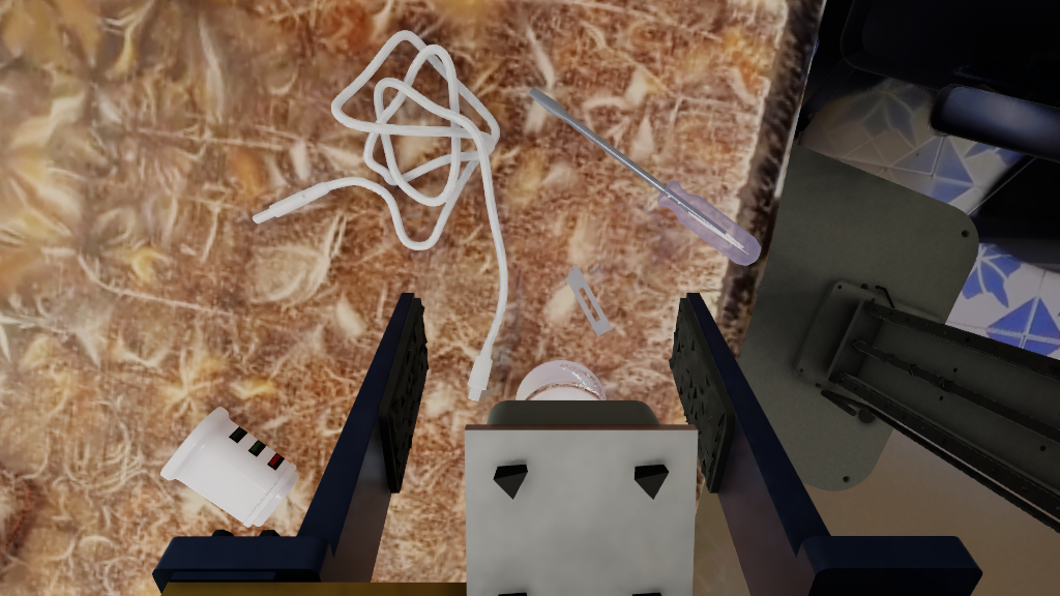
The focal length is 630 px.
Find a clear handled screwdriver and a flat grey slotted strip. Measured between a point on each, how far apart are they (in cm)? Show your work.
Clear handled screwdriver: at (700, 212), depth ~ 32.9 cm
Flat grey slotted strip: at (579, 282), depth ~ 35.0 cm
Difference in the image plane ~ 7.2 cm
Depth difference = 35.0 - 32.9 = 2.1 cm
Distance = sqrt(difference in the image plane**2 + depth difference**2) = sqrt(7.2**2 + 2.1**2) = 7.5 cm
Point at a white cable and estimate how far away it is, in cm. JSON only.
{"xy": [381, 125], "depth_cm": 29.4}
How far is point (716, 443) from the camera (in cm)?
14.5
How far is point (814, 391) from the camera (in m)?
1.06
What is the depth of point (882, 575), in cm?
10.0
